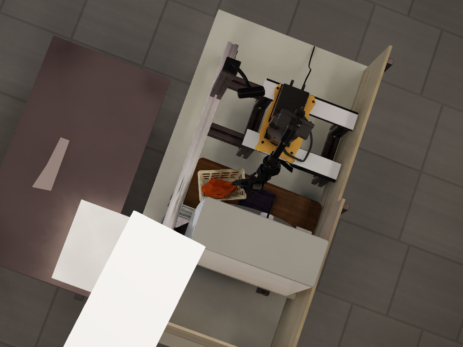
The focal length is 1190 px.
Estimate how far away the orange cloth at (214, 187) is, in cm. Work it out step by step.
Actual size ≈ 10.5 cm
Edge pixels: (202, 186), (234, 191)
Size in pixels = √((234 − 202)² + (191 − 186)²) = 32 px
Distance = focal length × actual size / size in pixels = 1190 × 10.5 / 32 = 390.5 cm
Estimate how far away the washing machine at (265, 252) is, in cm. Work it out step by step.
Actual size ≈ 42.8 cm
Edge pixels: (188, 224), (319, 272)
Size in pixels = √((319 − 188)² + (272 − 224)²) = 140 px
Distance = focal length × actual size / size in pixels = 1190 × 42.8 / 140 = 363.8 cm
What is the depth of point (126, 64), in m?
4.022
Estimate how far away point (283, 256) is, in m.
3.370
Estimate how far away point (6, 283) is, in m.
4.575
